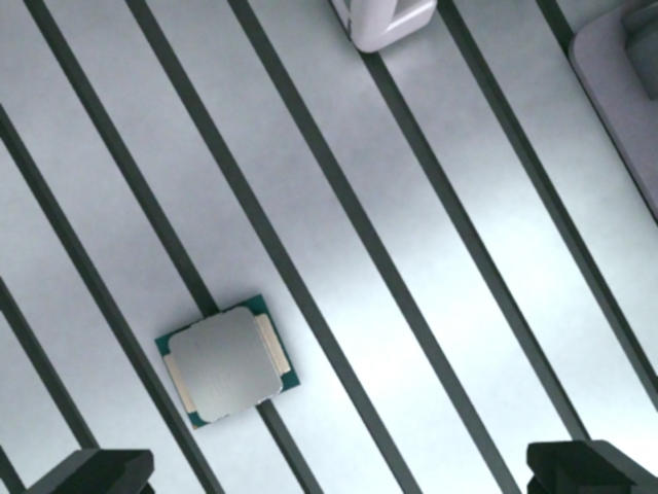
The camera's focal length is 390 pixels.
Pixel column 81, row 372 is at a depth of 179 millimetres.
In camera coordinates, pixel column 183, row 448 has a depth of 183 millimetres.
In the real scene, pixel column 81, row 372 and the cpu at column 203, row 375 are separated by 59 millimetres, point to point.
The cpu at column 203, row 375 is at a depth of 173 millimetres.
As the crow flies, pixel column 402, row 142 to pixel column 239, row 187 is 79 millimetres.
